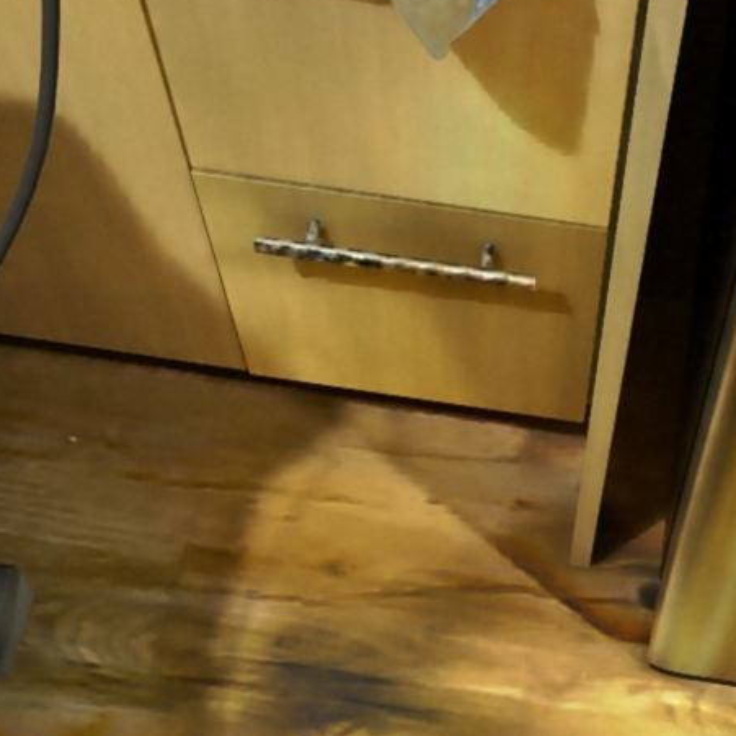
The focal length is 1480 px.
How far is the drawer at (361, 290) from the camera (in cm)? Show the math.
Physical span ≈ 29.6 cm
Edges: (218, 270), (595, 324)
Span in the image = sqrt((595 - 218)^2 + (324 - 270)^2) = 381 px
Distance from the camera = focal length * physical span / span in the image = 1480 * 29.6 / 381 = 115.0 cm
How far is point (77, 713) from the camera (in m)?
1.251
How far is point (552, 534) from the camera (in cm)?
134.4
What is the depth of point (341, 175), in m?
1.020
